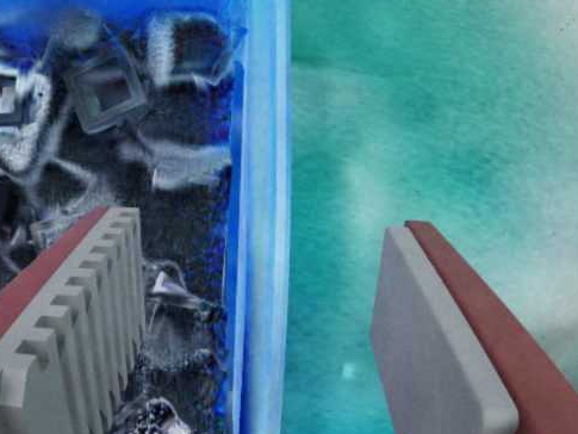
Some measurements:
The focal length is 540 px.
Input: Where along the depth axis is the surface at [154, 336], counting from the camera? [centimetres] Round it.
Output: Roughly 11 centimetres.
Input: Is the camera more than 3.2 centimetres away from the surface at [271, 327]?
Output: yep
Input: What's nearer the camera in this picture, the surface at [61, 103] or the surface at [126, 240]?
Output: The surface at [126, 240].
Input: Compute the depth of the surface at [185, 159] in camera coordinates. [centimetres] Round it.
Output: Estimated at 10 centimetres.
Input: Report the depth value at the surface at [74, 10]. [centimetres] Round it.
Output: I'd estimate 10 centimetres.
Input: How far away does the surface at [134, 128] sit from the point where this was shot? [centimetres] Round it.
Output: I'd say 11 centimetres.
